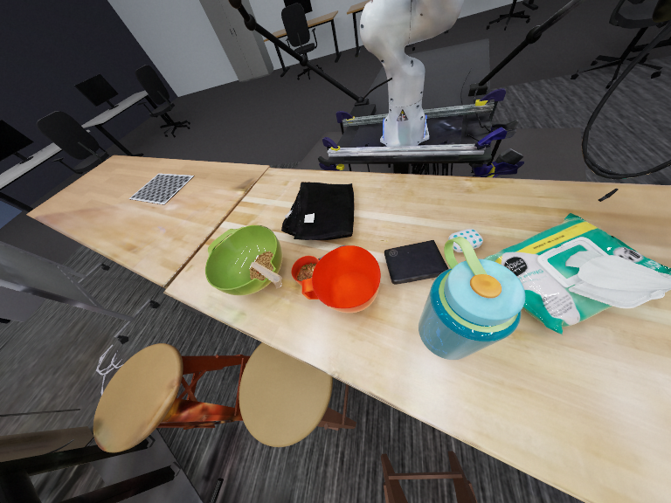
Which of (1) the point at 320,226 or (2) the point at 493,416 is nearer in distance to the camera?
(2) the point at 493,416

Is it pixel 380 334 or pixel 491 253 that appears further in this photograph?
pixel 491 253

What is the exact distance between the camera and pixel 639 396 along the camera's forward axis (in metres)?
0.28

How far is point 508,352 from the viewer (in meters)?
0.34

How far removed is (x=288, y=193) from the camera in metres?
0.74

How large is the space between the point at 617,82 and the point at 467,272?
315 mm

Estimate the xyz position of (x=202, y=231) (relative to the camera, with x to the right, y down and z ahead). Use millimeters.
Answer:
(-479, -71, 727)

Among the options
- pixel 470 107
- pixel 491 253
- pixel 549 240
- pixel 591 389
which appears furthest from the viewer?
pixel 470 107

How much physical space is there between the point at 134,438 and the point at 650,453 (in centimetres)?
120.3

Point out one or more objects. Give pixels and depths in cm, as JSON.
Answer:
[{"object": "calibration board", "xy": [152, 194], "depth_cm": 97.6}, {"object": "folded black cloth", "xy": [329, 218], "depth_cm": 56.7}, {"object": "blue water bottle", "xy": [453, 341], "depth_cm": 25.1}, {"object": "large red cup", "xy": [329, 282], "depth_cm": 47.6}, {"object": "green bowl", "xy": [241, 253], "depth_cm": 57.6}]

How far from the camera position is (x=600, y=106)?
26.8 centimetres

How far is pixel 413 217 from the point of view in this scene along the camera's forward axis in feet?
1.78

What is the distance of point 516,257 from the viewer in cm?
36.8

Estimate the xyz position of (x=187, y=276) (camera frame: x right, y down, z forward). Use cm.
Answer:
(-45.3, 7.6, 61.9)

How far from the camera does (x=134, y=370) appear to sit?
811 mm

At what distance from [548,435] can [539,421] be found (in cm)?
1.5

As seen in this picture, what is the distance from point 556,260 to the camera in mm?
349

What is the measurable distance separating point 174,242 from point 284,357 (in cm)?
57.6
